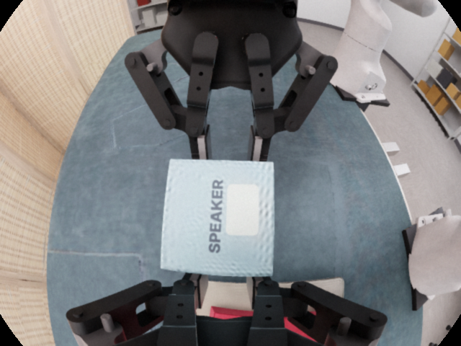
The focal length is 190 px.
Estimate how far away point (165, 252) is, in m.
0.10
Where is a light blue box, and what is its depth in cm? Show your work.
Location: (202, 198)
Endpoints: (162, 215), (274, 219)
Apparent span = √((274 − 162)² + (219 − 215)²) = 112 px
Actual span ≈ 6.8 cm
Distance = focal length × actual span ÷ apparent span = 190 × 6.8 ÷ 112 = 11.5 cm
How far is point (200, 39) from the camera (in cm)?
7.7
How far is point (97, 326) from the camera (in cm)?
4.4
